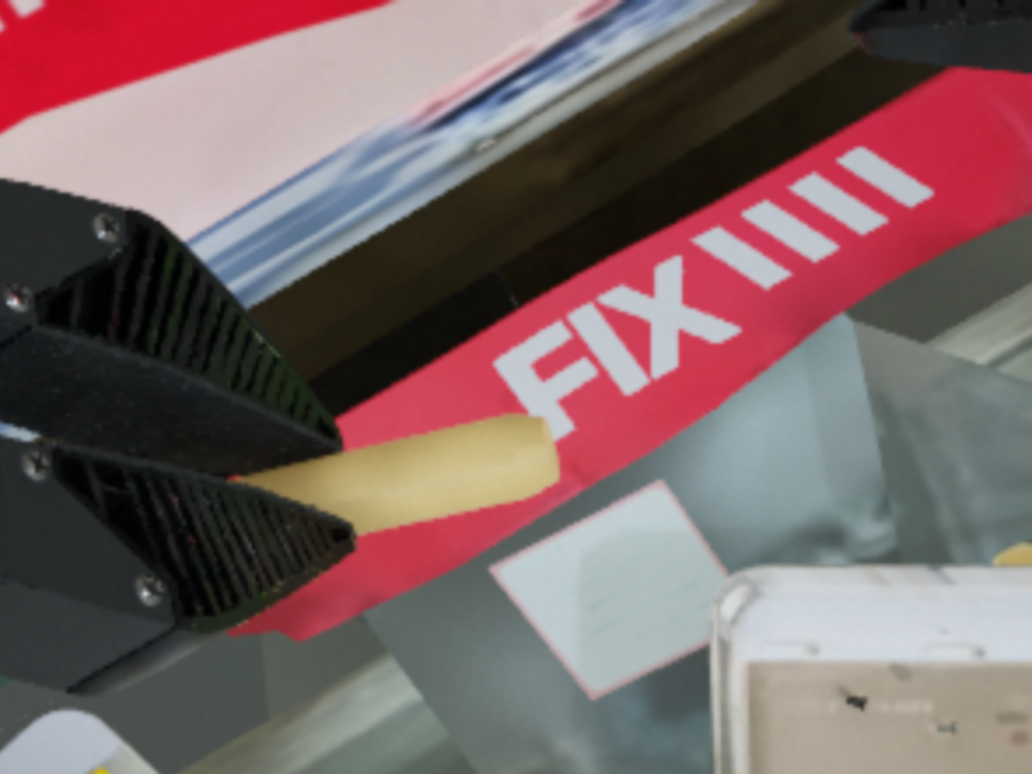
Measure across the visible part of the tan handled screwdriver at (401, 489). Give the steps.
Physical size ≈ 1.3 cm
Edge pixels: (390, 441), (409, 523)
Apparent size = √((409 - 390)² + (523 - 441)²) = 84 px
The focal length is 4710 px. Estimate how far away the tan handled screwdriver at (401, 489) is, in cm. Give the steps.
Depth = focal length × physical size / apparent size = 4710 × 1.3 / 84 = 72.9 cm
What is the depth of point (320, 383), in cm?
169.3
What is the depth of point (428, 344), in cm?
169.7
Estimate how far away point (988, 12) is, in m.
0.693
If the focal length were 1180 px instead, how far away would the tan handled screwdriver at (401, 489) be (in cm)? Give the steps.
Depth = focal length × physical size / apparent size = 1180 × 1.3 / 84 = 18.3 cm
